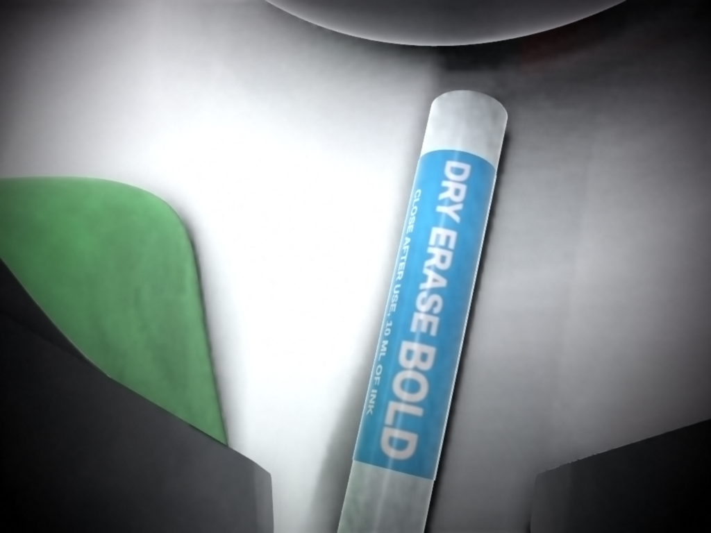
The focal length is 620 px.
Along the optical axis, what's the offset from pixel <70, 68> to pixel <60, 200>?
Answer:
-7.6 centimeters
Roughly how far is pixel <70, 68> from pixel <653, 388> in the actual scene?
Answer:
17.8 centimeters
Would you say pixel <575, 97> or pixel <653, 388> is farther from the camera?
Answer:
pixel <575, 97>
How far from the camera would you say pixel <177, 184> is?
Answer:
16.2 centimeters
